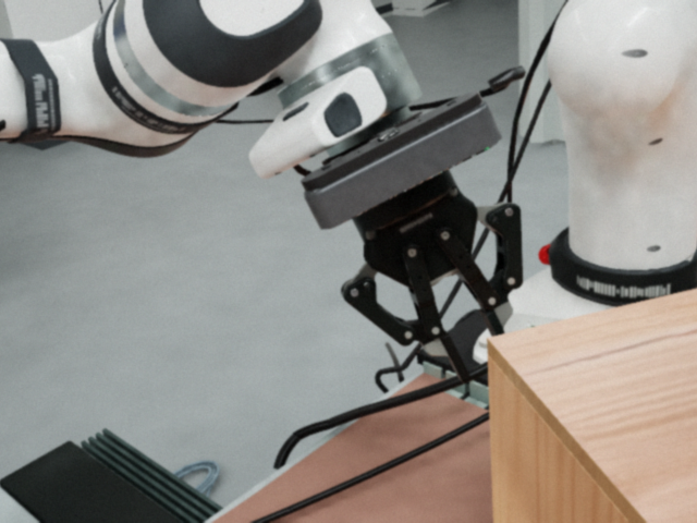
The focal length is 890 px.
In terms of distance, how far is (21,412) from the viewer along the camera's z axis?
2320mm

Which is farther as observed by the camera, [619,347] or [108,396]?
[108,396]

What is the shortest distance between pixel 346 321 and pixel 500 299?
77.48 inches

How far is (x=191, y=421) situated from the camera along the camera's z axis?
87.08 inches

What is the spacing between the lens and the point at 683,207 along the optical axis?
2.459 feet

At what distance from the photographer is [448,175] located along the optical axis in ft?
1.969

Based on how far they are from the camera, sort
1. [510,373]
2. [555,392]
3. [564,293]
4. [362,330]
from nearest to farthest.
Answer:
1. [555,392]
2. [510,373]
3. [564,293]
4. [362,330]

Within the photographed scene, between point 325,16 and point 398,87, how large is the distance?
0.210 ft

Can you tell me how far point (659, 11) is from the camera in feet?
2.041

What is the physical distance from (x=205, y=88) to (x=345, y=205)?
4.14 inches

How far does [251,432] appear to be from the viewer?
2.148 m

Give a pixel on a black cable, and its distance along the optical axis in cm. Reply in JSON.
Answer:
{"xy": [456, 433], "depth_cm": 78.7}

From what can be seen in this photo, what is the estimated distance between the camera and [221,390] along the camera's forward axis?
232.2 cm

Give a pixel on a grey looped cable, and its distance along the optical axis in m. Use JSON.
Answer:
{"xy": [181, 472], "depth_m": 2.021}

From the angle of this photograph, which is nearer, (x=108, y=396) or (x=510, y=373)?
(x=510, y=373)

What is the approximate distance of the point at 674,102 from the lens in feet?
2.176

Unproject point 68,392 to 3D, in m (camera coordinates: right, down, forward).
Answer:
(-0.755, 0.353, 2.384)

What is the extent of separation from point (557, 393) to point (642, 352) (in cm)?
7.1

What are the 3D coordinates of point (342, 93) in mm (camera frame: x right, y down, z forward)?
(-4, -103, 547)
